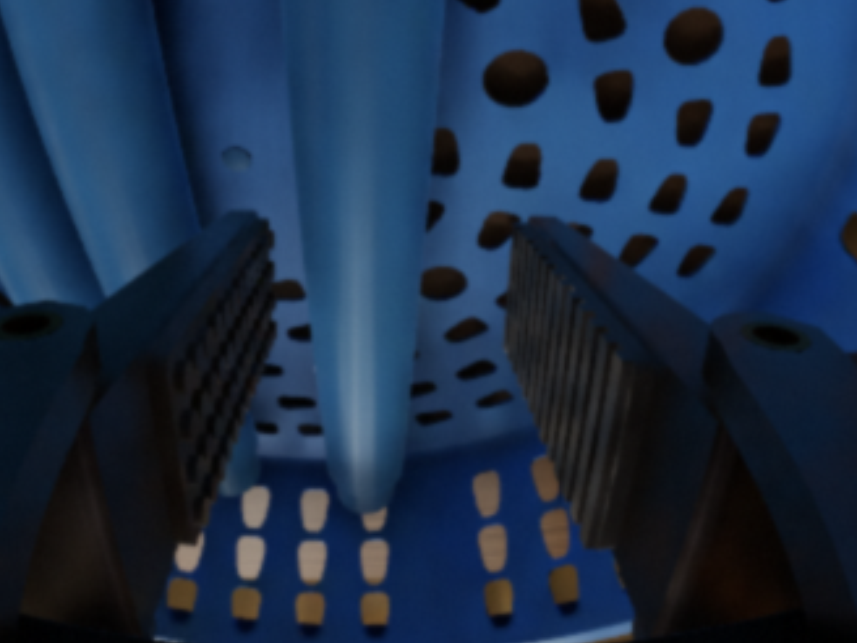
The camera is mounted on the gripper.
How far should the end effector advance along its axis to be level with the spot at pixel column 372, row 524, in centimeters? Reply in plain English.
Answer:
Along the gripper's pointing direction, the spot at pixel column 372, row 524 lies ahead of the fingertips by 10.9 centimetres.
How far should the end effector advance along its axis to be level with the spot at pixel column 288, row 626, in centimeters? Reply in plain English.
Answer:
Along the gripper's pointing direction, the spot at pixel column 288, row 626 lies ahead of the fingertips by 3.2 centimetres.
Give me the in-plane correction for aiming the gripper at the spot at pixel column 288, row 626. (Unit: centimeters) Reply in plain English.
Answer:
Aiming the tool tip at the spot at pixel column 288, row 626 without moving forward requires 2.9 centimetres left and 11.7 centimetres down.
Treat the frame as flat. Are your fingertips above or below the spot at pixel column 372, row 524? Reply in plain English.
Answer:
In the frame, the fingertips are above the spot at pixel column 372, row 524.
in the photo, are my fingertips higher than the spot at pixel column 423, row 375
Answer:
Yes.
